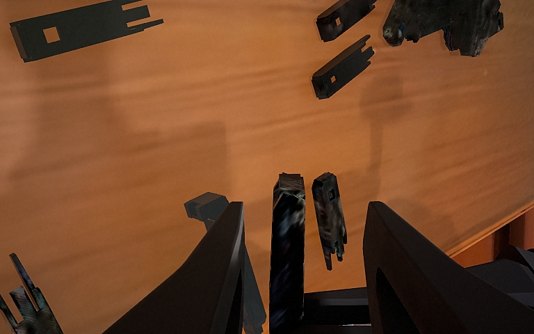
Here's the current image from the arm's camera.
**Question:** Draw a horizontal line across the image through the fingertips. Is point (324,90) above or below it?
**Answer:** Above

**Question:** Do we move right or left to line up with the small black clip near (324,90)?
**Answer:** right

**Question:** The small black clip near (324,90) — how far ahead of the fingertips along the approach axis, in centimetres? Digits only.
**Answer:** 15.2

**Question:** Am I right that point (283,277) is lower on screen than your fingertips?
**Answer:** Yes

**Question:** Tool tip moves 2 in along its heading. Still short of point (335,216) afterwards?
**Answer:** Yes

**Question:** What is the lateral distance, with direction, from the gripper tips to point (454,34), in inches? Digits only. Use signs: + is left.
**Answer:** -4.6

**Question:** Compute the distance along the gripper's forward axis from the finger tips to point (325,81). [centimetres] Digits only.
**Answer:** 15.4

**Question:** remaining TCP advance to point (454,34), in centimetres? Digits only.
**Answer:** 24.5

